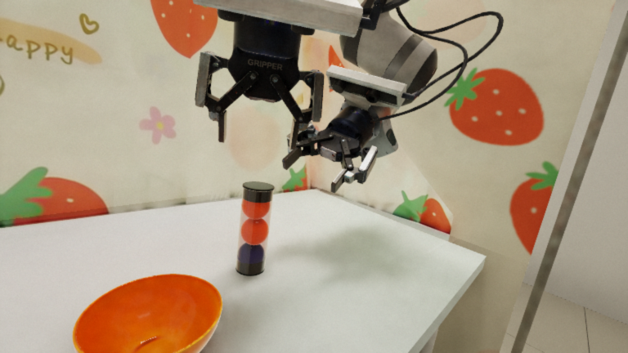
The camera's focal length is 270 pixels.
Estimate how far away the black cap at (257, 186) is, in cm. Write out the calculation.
Real span ≈ 4.6 cm
Opposite edges: (243, 186), (274, 186)
Span in pixels = 274 - 243 = 31 px
Depth = focal length · real span / span in pixels = 270 · 4.6 / 31 = 40.1 cm
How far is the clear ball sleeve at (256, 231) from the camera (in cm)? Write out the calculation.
Real span ≈ 4.4 cm
Opposite edges: (238, 230), (268, 233)
Span in pixels = √((268 - 238)² + (233 - 230)²) = 30 px
Depth = focal length · real span / span in pixels = 270 · 4.4 / 30 = 39.6 cm
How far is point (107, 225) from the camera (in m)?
0.497
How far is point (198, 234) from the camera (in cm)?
51.2
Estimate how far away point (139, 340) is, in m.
0.266
